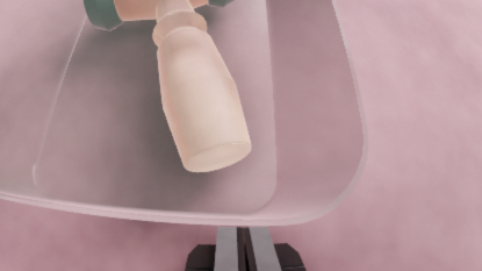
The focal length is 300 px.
how much the gripper must go left-right, up-down and front-back for touching the point at (443, 85)?
A. left 9.8 cm / up 4.9 cm / forward 4.9 cm B. right 9.8 cm / up 4.9 cm / forward 4.9 cm C. right 9.8 cm / down 4.9 cm / forward 4.9 cm D. left 9.8 cm / down 4.9 cm / forward 4.9 cm
Answer: B
I need to line up with the point at (373, 258). How far sideways?
A. right 4.5 cm B. left 4.5 cm
Answer: A
tcp to the point at (373, 258) along the approach axis, how far
Answer in cm.
Answer: 1.0 cm.
